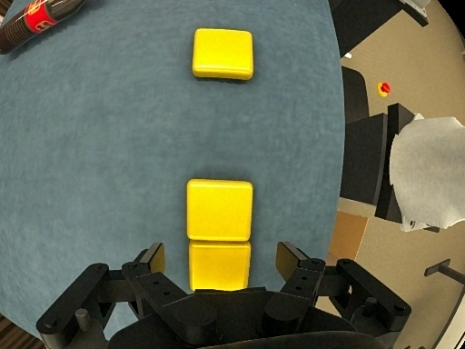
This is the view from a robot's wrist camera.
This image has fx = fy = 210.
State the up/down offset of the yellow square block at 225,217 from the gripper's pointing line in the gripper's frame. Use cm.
Up 1.4 cm.
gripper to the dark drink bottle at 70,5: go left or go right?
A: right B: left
B
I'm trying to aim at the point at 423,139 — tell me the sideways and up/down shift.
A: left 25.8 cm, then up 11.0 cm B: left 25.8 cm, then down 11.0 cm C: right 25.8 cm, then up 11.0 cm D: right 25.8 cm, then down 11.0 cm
C
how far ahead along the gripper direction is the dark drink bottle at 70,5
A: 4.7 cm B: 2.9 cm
A
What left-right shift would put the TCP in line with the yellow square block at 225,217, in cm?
Right 0.8 cm.
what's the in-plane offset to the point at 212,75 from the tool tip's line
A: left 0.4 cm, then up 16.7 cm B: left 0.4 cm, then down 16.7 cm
A
